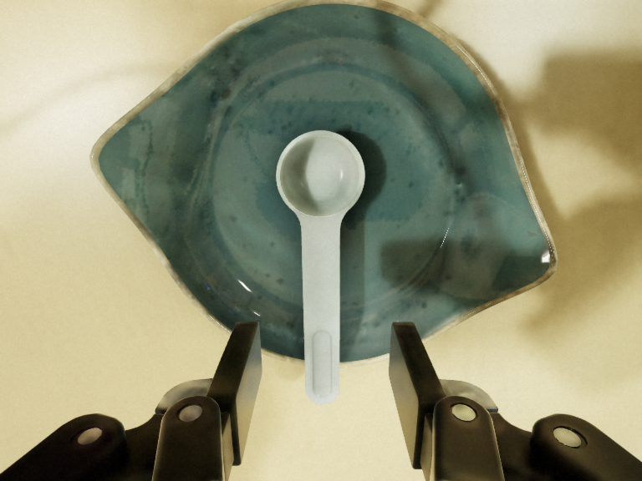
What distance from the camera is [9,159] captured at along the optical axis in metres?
0.21

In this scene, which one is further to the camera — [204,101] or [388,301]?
[388,301]

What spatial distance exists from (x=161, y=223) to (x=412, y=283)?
14.2cm

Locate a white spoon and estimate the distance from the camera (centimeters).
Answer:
(313,175), 19.8 centimeters

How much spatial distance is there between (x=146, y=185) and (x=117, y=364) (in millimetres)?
143

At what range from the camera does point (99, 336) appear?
0.798ft

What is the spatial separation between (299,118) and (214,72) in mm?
46

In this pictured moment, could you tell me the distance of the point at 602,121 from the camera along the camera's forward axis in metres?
0.20

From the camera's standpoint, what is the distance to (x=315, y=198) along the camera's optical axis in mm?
199

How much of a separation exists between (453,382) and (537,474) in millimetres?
27

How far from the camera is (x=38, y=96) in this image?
0.20 meters

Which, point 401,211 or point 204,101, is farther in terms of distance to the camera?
point 401,211

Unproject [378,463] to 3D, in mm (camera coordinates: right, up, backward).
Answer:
(43, -167, -276)

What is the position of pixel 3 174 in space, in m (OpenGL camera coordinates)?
(-0.182, 0.038, -0.212)

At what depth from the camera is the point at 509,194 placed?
183 mm

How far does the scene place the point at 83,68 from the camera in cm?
19.6

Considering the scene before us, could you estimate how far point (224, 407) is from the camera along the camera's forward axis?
0.286 ft

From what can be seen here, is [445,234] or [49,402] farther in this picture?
[49,402]
